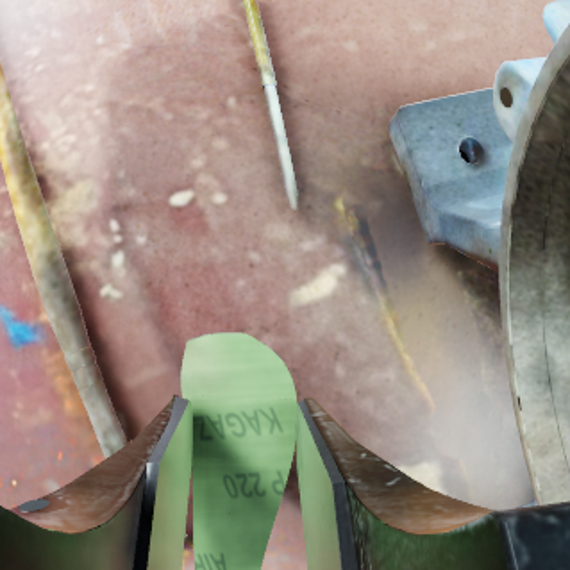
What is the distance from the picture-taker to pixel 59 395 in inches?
7.09

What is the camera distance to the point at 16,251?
0.600 feet

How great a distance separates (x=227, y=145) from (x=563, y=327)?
133mm

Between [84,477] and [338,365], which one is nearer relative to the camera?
[84,477]

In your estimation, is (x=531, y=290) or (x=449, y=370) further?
(x=449, y=370)

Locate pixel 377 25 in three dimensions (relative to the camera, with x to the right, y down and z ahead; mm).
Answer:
(41, -110, 202)

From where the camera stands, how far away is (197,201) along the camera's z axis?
0.624 feet

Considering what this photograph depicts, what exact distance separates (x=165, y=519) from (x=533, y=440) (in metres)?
0.111

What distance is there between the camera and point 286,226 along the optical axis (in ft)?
0.631

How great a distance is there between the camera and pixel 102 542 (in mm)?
59

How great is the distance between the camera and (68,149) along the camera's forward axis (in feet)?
0.615

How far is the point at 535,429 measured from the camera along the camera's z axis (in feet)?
0.468

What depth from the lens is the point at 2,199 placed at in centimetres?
18.4

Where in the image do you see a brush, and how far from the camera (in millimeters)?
(65, 306), 170 millimeters

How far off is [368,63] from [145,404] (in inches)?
6.34

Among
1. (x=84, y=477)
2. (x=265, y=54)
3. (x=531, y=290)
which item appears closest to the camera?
(x=84, y=477)

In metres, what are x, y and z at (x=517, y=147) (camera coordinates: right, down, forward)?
(0.054, -0.032, 0.111)

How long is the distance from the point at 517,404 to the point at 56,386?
6.33 inches
